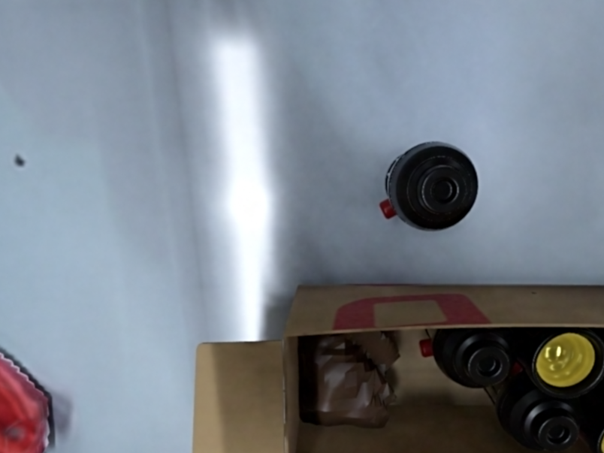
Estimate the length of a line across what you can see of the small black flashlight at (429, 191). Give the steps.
Real size ≈ 3.8 cm
Edges: (420, 229), (442, 142)
Size in the image = √((442 − 420)² + (229 − 142)²) = 90 px
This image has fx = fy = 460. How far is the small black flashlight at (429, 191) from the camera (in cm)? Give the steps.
Distance from the camera = focal length × real size / size in the image = 460 × 3.8 / 90 = 19.4 cm
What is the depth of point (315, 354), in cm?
24.5
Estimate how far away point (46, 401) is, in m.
0.28
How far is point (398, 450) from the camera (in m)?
0.24
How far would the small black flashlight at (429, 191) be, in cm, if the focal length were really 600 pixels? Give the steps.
Distance from the camera = focal length × real size / size in the image = 600 × 3.8 / 90 = 25.3 cm
